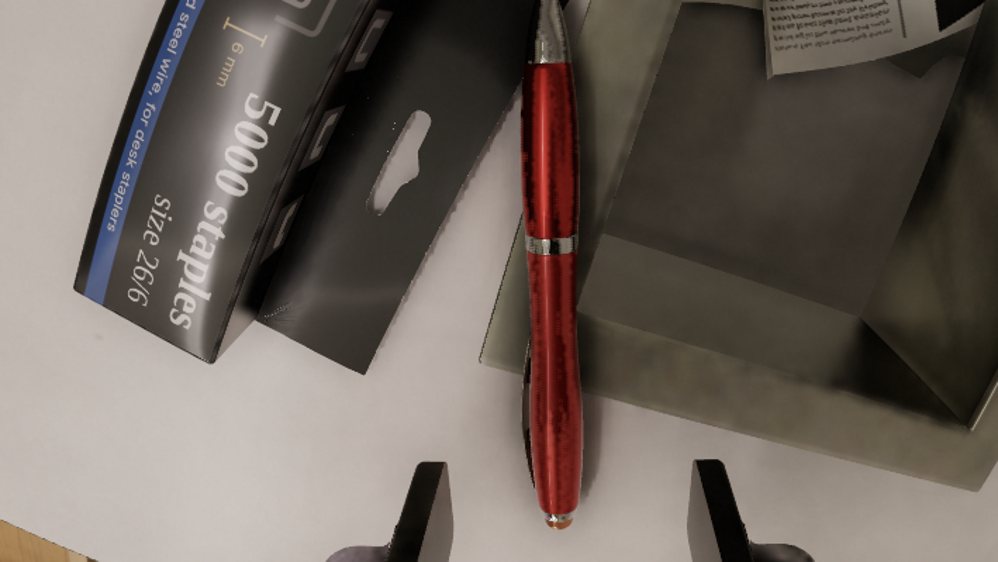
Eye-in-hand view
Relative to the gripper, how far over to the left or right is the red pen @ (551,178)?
Left 4mm.
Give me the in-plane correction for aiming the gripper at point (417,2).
Left 34mm, then up 106mm.
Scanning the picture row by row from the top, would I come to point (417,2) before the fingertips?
Yes.
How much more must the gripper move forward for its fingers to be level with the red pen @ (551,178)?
Roughly 16mm.
